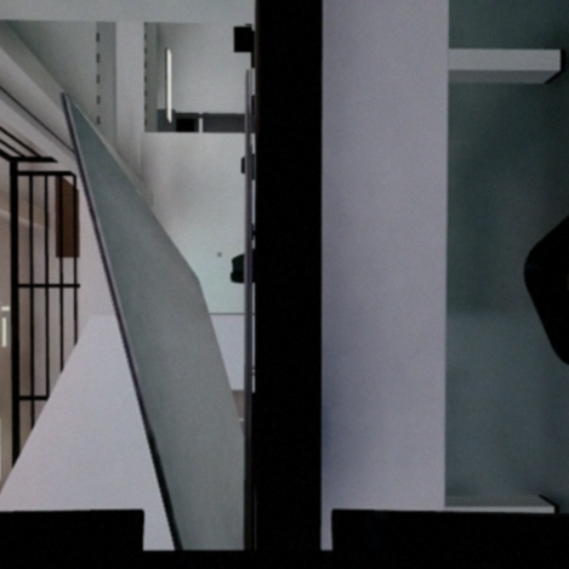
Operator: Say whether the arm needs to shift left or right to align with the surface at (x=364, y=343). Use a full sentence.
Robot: To center on the surface at (x=364, y=343), the arm must translate right.
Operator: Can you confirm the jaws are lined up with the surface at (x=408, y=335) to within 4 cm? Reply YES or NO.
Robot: NO
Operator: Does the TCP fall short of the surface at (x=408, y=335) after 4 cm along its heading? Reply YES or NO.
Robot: YES
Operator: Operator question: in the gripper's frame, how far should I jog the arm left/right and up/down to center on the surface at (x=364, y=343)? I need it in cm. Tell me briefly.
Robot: Move the gripper 5.2 cm right and 5.3 cm up.
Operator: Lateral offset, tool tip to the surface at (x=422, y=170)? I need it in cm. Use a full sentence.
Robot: To line the gripper up with the surface at (x=422, y=170), it needs to move 7.7 cm right.
